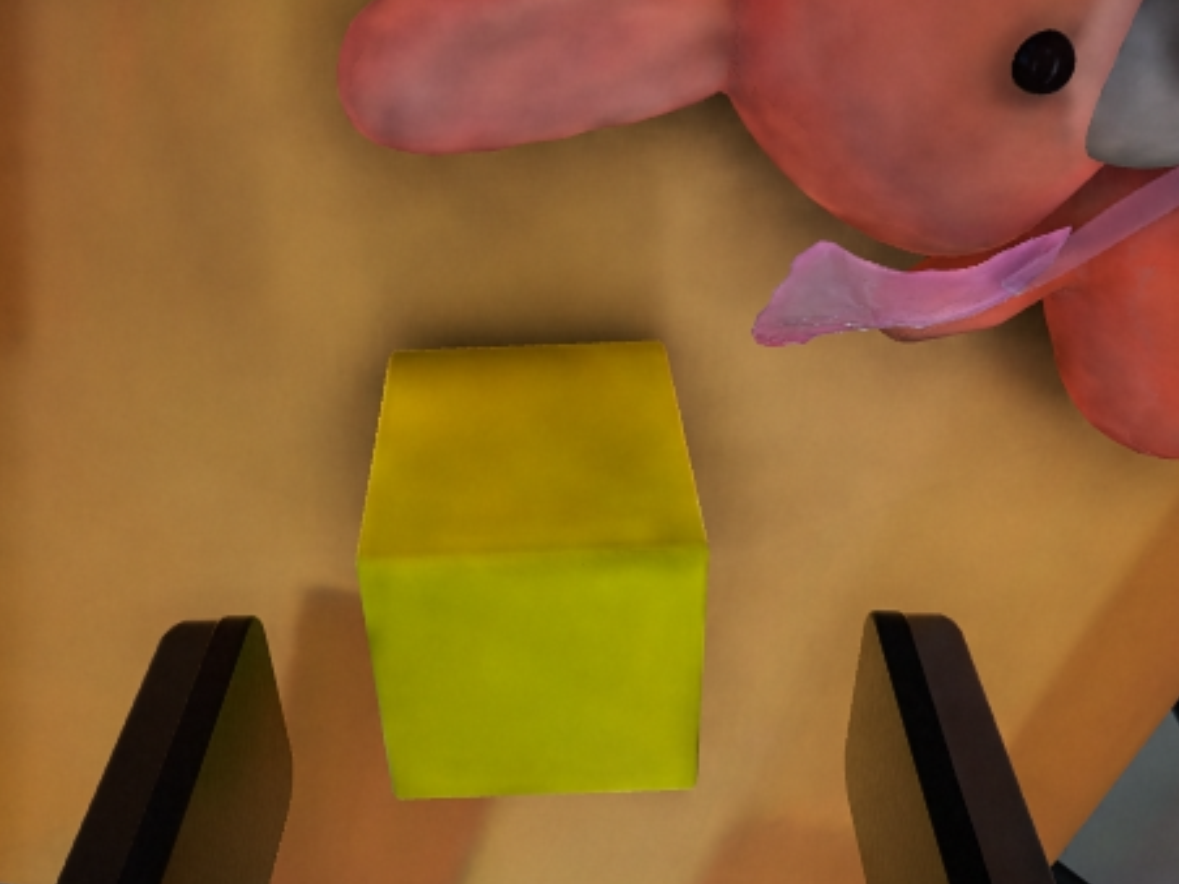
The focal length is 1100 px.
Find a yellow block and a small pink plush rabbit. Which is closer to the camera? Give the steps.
Yellow block: pixel (564, 481), depth ~ 9.0 cm
Small pink plush rabbit: pixel (1143, 95), depth ~ 6.5 cm
Comparison: 6.5 < 9.0
Closer to the camera: small pink plush rabbit
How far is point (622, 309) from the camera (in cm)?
10.7
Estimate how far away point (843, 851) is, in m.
0.150
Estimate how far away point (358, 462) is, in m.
0.116
